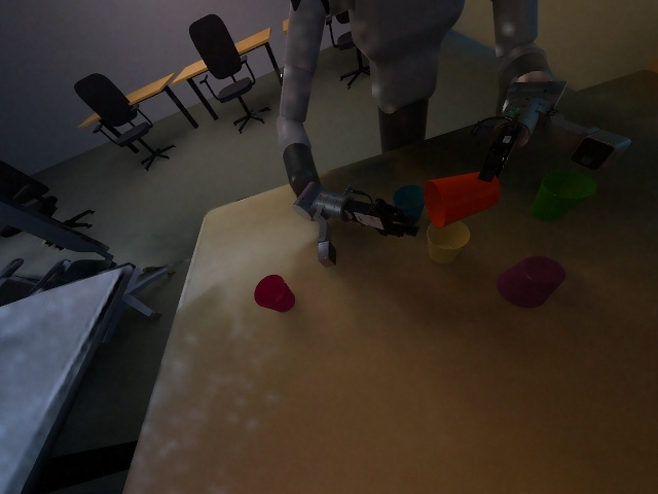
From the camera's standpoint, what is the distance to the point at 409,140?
76.3 centimetres

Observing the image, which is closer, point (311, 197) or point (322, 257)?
point (322, 257)

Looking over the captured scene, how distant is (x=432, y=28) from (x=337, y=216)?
538 millimetres

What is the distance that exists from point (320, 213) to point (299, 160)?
18.3 cm

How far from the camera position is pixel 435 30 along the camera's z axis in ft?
1.725

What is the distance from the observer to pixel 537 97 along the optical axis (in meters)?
0.379

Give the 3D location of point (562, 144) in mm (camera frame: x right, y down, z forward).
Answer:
(380, -166, 340)

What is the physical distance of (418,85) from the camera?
2.073ft

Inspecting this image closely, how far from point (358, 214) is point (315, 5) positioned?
1.686 ft

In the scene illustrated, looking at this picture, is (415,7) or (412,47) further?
(412,47)

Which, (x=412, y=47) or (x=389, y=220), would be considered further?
(x=412, y=47)

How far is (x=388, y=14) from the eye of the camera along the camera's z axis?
1.599 feet

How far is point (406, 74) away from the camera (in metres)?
0.604

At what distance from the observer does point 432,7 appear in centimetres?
48.9

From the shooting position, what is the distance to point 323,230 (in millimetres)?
442

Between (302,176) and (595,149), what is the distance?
1.668ft

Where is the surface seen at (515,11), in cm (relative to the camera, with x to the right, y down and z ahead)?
(45.2, -56.9, 50.6)
